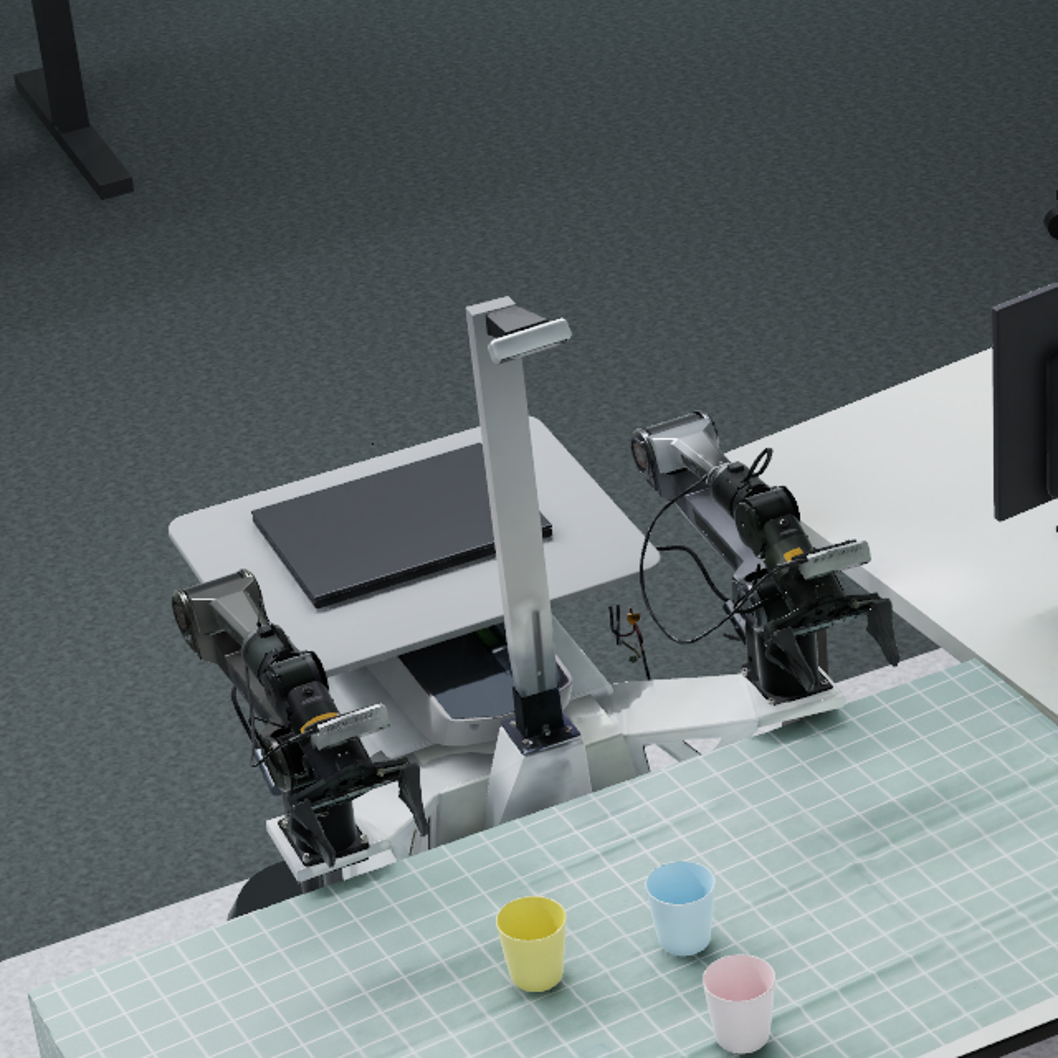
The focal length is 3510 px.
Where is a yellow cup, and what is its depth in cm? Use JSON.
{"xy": [528, 956], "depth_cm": 374.7}
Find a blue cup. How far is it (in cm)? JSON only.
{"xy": [685, 931], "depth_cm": 378.8}
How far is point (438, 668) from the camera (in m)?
4.273
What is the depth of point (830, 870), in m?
3.916
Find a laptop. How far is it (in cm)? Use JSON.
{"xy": [366, 541], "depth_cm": 437.8}
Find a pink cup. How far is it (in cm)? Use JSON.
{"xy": [731, 986], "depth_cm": 370.1}
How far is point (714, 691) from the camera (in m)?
4.220
